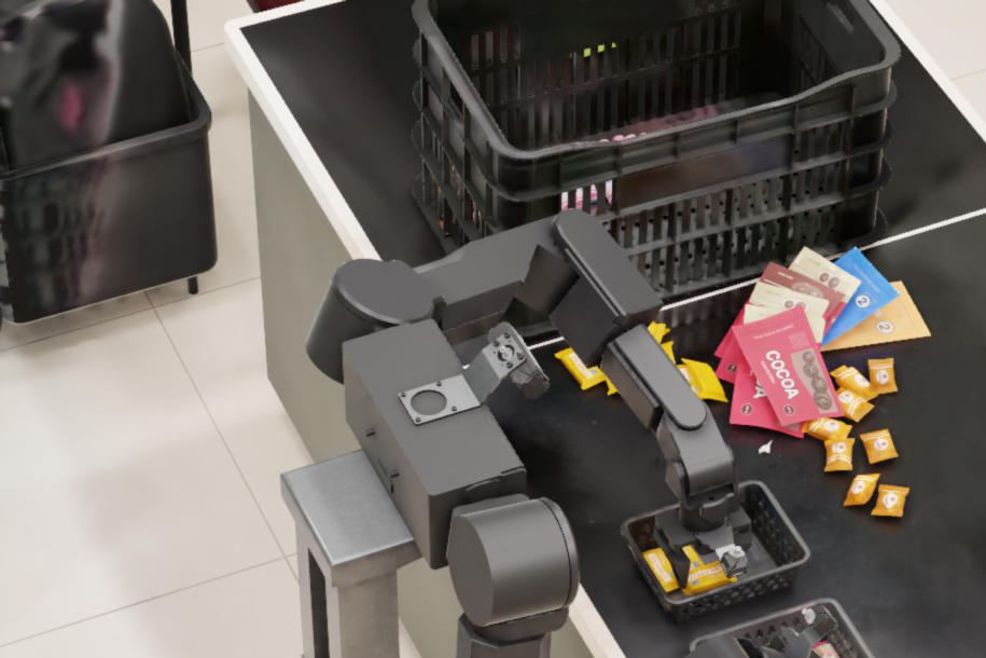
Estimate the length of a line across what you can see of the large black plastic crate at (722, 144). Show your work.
Real span ≈ 63.2 cm
Edges: (418, 150), (882, 150)
Span in the image = 882 - 418 = 464 px
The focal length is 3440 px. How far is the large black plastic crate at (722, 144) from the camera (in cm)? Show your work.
Distance from the camera = focal length × real span / span in the image = 3440 × 63.2 / 464 = 468.6 cm
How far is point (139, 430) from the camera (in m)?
5.59
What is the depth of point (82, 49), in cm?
540.4
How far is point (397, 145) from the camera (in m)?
4.87
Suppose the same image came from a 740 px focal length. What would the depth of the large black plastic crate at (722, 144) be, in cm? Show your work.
Distance from the camera = focal length × real span / span in the image = 740 × 63.2 / 464 = 100.8 cm
